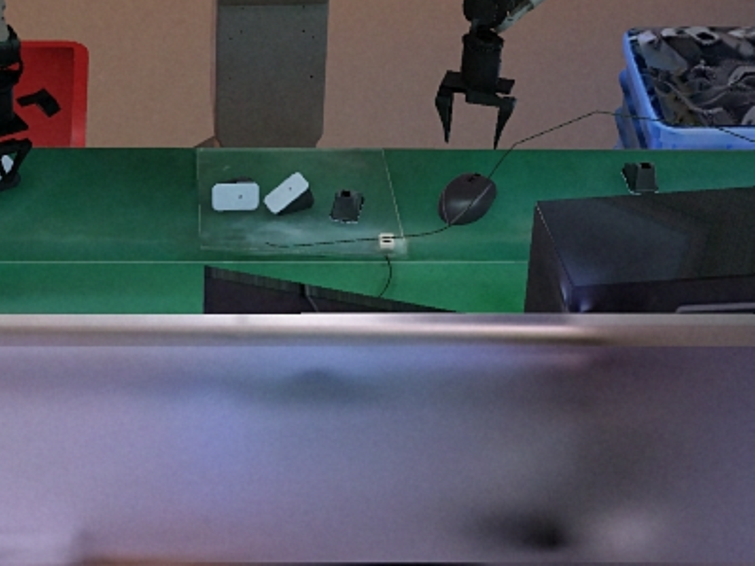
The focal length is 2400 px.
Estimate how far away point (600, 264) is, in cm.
287.6
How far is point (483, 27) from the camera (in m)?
3.51
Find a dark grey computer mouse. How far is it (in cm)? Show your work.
Pixel: (458, 194)
Opposite edges: (448, 182), (482, 215)
Size in the image = √((482 - 448)² + (215 - 182)²) = 47 px
Actual size ≈ 7.3 cm
Distance from the camera = focal length × actual size / size in the image = 2400 × 7.3 / 47 = 372.8 cm
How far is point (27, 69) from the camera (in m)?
4.39
